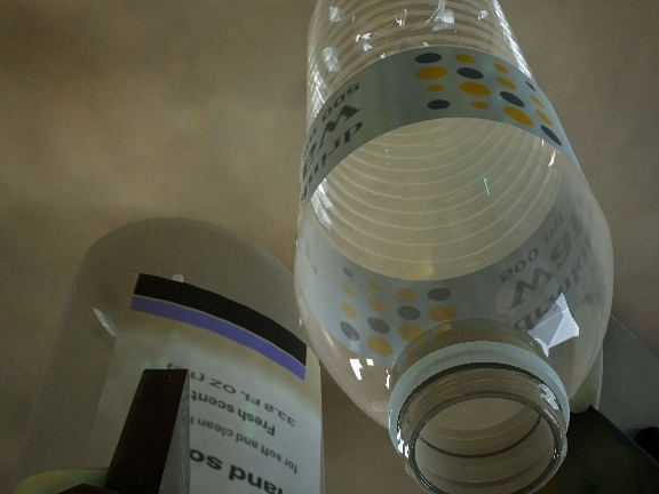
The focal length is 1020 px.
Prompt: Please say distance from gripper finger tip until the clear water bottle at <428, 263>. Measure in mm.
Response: Distance is 21 mm.

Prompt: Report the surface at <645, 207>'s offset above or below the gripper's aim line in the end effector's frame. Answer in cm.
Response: The up/down move of the end effector in its own frame that lines it up with the surface at <645, 207> is 2.9 cm down.

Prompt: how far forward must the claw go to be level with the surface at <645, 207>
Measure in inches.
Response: About 7.5 in.

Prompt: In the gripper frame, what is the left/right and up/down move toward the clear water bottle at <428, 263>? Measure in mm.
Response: It's 5 mm to the left and 20 mm up in the gripper's frame.

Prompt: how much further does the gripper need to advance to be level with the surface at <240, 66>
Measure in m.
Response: 0.178 m forward.

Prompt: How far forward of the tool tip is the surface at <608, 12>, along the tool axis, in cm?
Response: 17.5 cm more.

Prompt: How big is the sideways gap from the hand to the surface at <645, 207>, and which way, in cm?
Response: About 9.7 cm to the right, I think.

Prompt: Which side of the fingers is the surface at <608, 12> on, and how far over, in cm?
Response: Best guess: 7.1 cm to the right.

